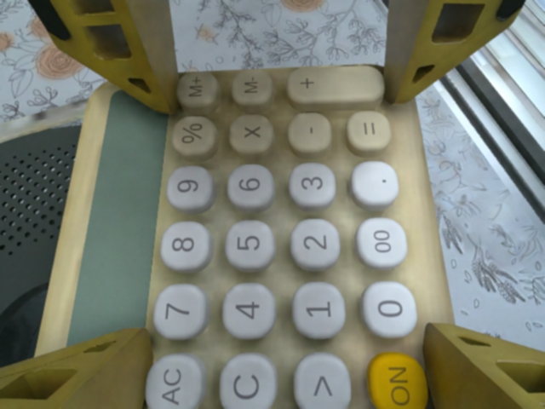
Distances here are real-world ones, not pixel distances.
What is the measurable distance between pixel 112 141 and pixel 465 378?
4.91 inches

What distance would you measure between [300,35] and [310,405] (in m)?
0.27

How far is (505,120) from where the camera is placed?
25.9 cm

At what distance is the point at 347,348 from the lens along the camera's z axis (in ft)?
0.32

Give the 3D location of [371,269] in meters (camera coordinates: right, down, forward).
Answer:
(0.030, 0.020, 0.103)

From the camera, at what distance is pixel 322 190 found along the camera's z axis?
106 millimetres

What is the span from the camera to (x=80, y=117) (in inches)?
9.44

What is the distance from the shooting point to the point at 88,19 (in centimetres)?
9.0

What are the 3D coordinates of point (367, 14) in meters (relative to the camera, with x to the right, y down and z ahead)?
(0.080, -0.159, 0.284)

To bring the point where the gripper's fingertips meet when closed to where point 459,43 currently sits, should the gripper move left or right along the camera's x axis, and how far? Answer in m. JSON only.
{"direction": "right", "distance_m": 0.050}

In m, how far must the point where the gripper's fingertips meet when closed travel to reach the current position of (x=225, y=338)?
0.02

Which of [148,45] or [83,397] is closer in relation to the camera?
[83,397]

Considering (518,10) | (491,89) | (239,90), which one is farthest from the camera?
(491,89)

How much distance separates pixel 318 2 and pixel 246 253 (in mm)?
269

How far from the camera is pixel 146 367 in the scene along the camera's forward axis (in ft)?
0.30

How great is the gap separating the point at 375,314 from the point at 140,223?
7.8 cm

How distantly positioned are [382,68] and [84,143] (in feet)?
0.37

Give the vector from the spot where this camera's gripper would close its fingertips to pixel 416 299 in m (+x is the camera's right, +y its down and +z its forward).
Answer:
(0.039, -0.010, 0.006)

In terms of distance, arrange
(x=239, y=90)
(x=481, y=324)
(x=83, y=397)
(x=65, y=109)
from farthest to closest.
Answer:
(x=65, y=109) → (x=481, y=324) → (x=239, y=90) → (x=83, y=397)

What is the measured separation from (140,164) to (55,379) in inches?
2.70

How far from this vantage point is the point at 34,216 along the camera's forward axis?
0.14 meters

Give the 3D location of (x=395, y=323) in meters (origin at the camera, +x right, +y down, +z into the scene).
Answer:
(0.034, 0.032, 0.092)

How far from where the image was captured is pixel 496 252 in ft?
0.69

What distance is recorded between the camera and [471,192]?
0.737 ft

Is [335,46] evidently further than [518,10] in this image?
Yes

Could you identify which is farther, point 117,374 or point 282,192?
point 282,192

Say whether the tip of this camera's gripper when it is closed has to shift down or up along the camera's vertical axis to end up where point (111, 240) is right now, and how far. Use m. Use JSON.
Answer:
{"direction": "up", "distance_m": 0.026}
